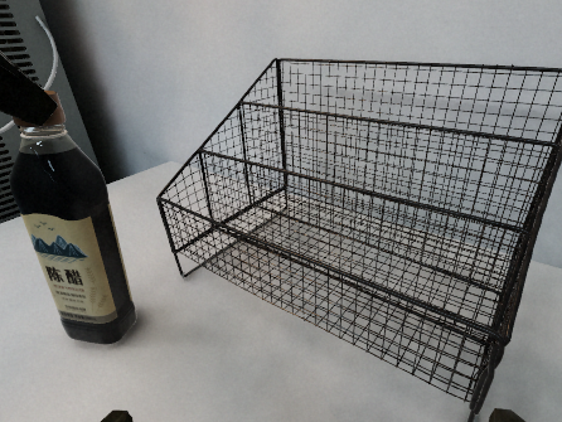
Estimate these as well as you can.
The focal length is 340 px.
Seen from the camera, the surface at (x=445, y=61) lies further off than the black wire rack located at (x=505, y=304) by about 15.3 cm.
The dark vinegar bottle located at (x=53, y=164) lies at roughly 27.7 cm from the camera.
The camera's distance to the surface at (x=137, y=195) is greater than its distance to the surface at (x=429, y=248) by 22.5 cm.
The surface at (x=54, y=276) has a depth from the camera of 32.4 cm.
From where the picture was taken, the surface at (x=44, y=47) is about 75.5 cm away.
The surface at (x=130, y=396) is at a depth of 30.8 cm.
